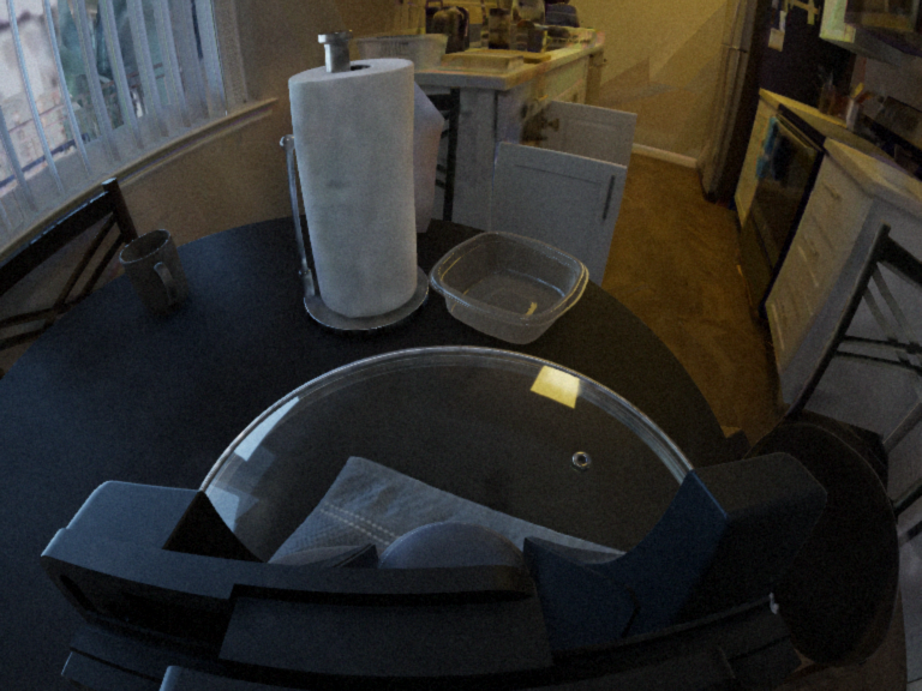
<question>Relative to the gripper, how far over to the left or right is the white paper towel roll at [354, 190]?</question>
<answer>80mm to the left</answer>
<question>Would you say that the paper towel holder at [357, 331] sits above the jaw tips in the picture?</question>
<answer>yes</answer>
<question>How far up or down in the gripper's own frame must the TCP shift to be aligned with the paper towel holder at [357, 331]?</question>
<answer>63mm down</answer>
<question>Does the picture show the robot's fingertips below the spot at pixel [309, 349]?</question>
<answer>yes</answer>
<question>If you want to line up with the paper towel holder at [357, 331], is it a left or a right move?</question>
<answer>left</answer>
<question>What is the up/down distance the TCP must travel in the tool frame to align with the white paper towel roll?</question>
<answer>102mm up</answer>
